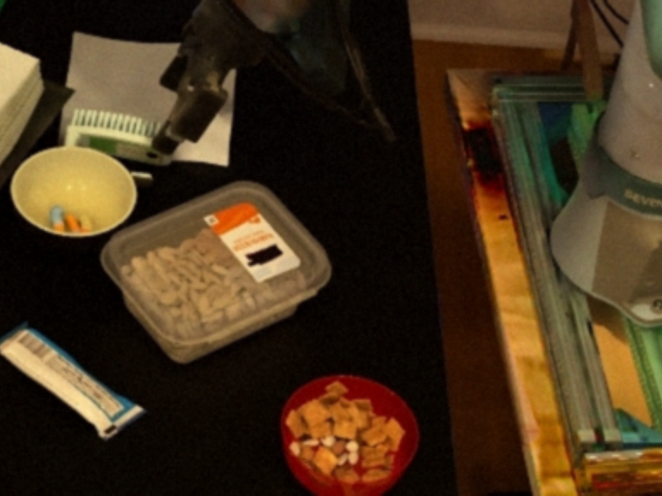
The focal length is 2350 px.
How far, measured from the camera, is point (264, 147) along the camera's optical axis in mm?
2318

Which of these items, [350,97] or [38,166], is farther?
[350,97]

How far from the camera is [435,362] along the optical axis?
2155mm

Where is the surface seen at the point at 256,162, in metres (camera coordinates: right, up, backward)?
(-0.073, 0.083, -2.302)

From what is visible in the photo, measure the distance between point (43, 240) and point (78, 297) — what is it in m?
0.063

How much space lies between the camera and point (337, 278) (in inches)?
87.03

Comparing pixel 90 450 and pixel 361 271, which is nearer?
pixel 90 450

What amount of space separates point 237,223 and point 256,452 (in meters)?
0.223

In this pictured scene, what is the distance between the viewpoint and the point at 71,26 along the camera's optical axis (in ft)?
7.877

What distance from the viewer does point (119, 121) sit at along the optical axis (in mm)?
2257

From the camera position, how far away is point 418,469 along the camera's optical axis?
81.36 inches

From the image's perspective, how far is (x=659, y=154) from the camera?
2.001 meters

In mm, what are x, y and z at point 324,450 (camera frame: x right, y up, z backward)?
(-5, -174, -2023)

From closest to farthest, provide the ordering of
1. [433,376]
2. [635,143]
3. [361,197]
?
[635,143]
[433,376]
[361,197]

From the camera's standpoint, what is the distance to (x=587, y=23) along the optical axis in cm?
233.8

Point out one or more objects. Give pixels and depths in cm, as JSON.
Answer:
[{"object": "clear plastic food container", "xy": [173, 272], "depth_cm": 209.7}, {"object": "bowl", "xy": [62, 179], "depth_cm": 220.3}]

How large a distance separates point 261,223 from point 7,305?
24.2 cm

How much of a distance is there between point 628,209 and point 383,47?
1.559ft
